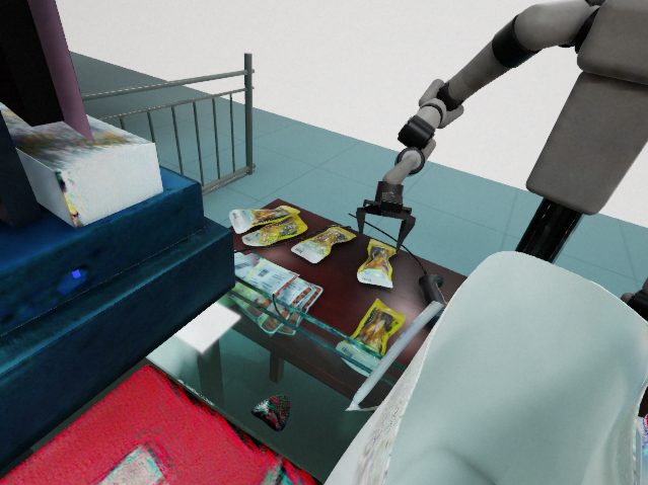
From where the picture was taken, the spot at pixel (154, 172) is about 15.3 inches away.
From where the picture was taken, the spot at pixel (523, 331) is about 12.2 inches away.
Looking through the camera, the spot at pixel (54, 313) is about 13.9 inches away.
